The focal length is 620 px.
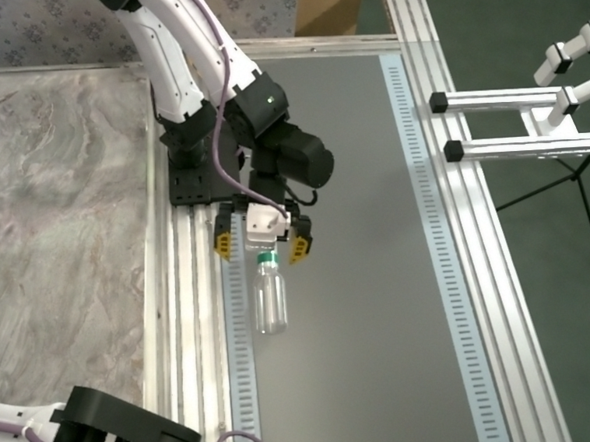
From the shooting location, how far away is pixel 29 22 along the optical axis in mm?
1213

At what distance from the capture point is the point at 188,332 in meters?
0.98

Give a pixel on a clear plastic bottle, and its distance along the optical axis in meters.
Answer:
[272,306], 0.956 meters

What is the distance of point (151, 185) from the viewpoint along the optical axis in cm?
113.5

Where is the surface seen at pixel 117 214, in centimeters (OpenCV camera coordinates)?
(-31.1, -1.2, 107.8)

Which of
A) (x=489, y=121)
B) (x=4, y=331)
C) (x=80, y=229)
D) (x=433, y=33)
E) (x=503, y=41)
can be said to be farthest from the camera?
(x=503, y=41)

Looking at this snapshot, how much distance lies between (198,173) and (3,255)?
1.164 ft

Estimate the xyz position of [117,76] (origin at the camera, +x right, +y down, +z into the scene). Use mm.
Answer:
(-358, -290, 1236)

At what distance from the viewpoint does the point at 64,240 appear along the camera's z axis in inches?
41.12

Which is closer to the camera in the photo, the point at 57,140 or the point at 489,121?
the point at 57,140

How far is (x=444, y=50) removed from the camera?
8.015 feet

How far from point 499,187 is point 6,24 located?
1589 millimetres

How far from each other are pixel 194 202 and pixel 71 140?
281mm

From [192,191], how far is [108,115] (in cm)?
25.8

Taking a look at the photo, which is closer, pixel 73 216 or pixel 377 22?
pixel 73 216

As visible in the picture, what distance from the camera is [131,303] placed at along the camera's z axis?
1.00 meters

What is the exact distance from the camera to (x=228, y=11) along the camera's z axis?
1.25 metres

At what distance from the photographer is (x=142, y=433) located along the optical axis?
1.572 feet
